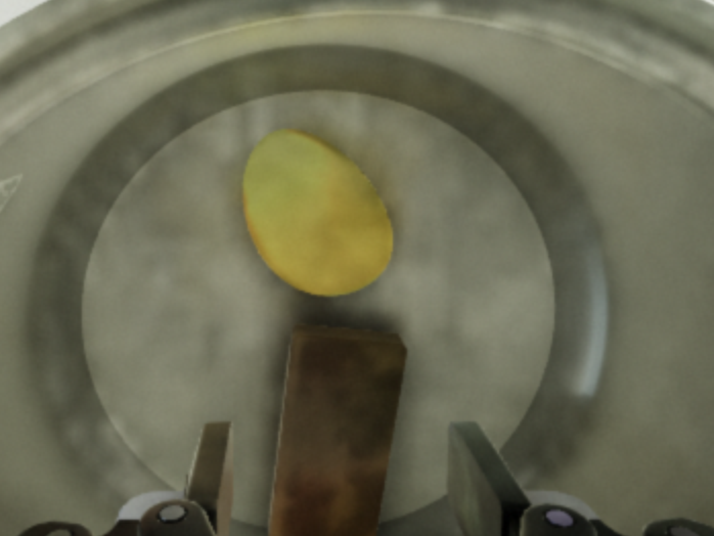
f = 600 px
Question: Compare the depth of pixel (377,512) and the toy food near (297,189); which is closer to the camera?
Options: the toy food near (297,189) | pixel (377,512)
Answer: the toy food near (297,189)

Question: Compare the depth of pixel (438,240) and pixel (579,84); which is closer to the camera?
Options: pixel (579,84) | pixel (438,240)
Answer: pixel (579,84)

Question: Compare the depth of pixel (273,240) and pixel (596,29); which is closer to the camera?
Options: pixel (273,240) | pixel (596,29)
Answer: pixel (596,29)

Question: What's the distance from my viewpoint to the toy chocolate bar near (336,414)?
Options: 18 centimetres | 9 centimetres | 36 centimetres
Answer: 18 centimetres

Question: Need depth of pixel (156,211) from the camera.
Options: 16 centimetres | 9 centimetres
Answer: 16 centimetres

